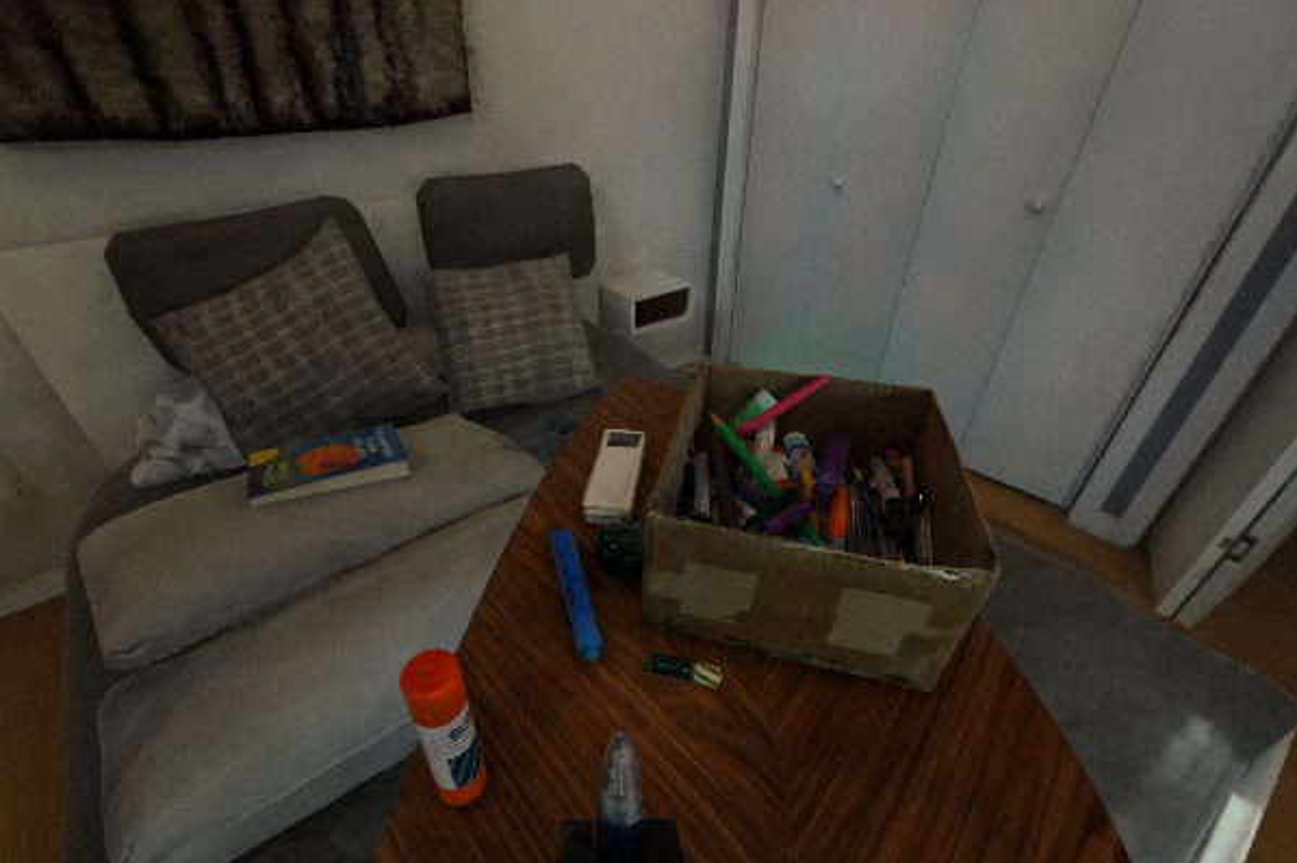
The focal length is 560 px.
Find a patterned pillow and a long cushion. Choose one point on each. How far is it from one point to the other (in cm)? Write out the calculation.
Patterned pillow: pixel (317, 337), depth ≈ 137.8 cm
Long cushion: pixel (189, 601), depth ≈ 71.8 cm
Gap across the image ≈ 52.7 cm
Depth gap = 137.8 - 71.8 = 66.0 cm
Straight-line distance = √(gap across the image² + depth gap²) = √(52.7² + 66.0²) = 84.5 cm
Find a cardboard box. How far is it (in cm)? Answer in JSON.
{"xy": [846, 627], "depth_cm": 34.6}
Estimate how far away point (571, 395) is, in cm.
163.5
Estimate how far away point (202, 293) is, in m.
1.528
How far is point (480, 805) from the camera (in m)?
0.308
